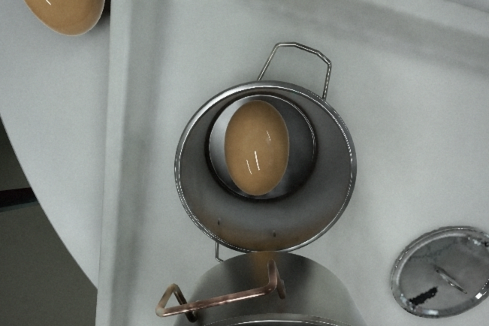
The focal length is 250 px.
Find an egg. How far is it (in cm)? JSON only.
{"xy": [258, 174], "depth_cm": 15.6}
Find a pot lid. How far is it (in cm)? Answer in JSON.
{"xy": [441, 284], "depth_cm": 23.6}
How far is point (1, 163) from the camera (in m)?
0.959
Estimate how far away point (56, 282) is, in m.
1.140
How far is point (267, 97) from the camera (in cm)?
18.3
